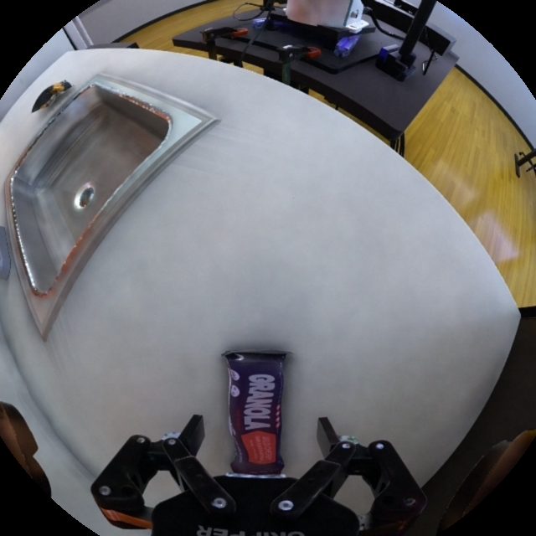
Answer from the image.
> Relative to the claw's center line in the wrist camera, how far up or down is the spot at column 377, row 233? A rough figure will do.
You need 6 in up.
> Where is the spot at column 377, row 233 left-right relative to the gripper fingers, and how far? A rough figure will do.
Close to 4 in to the right.
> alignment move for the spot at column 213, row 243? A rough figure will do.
Shift 2 in to the left and 6 in up.
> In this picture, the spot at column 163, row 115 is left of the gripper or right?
The spot at column 163, row 115? left.
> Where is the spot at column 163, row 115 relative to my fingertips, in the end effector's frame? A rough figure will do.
The hand-frame displacement from the fingertips to the spot at column 163, row 115 is 5 in to the left, 13 in up and 1 in forward.
